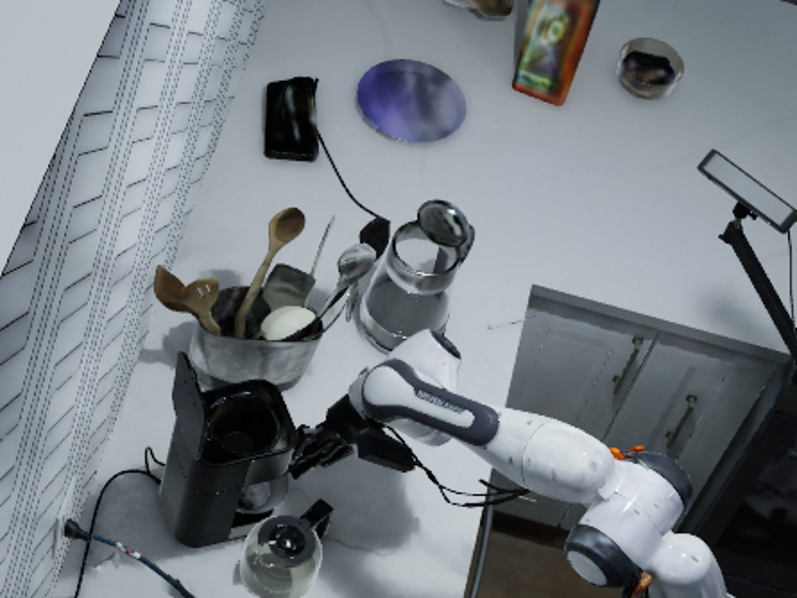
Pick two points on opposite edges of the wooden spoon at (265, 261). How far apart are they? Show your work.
Physical span: about 21.8 cm
Edges: (234, 318), (296, 207)
Apparent span = sqrt((296 - 234)^2 + (318 - 207)^2) = 127 px
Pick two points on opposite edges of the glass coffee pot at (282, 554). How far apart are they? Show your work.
Physical span: about 12.3 cm
Edges: (247, 538), (322, 557)
Apparent span = sqrt((322 - 247)^2 + (557 - 538)^2) = 77 px
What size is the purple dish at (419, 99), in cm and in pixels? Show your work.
Physical span: about 21.7 cm
Edges: (356, 90), (465, 111)
Apparent span = sqrt((465 - 356)^2 + (111 - 90)^2) = 111 px
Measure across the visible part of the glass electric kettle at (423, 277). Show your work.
Physical span: about 13.6 cm
Edges: (381, 260), (454, 289)
Apparent span = sqrt((454 - 381)^2 + (289 - 260)^2) = 79 px
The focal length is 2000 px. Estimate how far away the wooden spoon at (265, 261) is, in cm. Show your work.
Depth = focal length * physical span / apparent span = 2000 * 21.8 / 127 = 343.3 cm
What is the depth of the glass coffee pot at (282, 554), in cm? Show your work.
Depth = focal length * physical span / apparent span = 2000 * 12.3 / 77 = 319.5 cm
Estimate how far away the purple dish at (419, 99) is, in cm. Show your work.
Depth = focal length * physical span / apparent span = 2000 * 21.7 / 111 = 391.0 cm
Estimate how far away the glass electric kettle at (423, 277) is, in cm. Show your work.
Depth = focal length * physical span / apparent span = 2000 * 13.6 / 79 = 344.3 cm
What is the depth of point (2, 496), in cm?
226.7
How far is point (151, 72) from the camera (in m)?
2.479
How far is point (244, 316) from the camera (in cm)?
338.0
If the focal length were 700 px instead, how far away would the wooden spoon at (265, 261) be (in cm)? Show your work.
Depth = focal length * physical span / apparent span = 700 * 21.8 / 127 = 120.2 cm
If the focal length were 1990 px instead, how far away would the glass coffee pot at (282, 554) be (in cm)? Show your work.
Depth = focal length * physical span / apparent span = 1990 * 12.3 / 77 = 317.9 cm
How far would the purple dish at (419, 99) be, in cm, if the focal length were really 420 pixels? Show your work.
Depth = focal length * physical span / apparent span = 420 * 21.7 / 111 = 82.1 cm
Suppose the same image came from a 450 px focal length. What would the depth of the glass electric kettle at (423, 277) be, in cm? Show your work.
Depth = focal length * physical span / apparent span = 450 * 13.6 / 79 = 77.5 cm
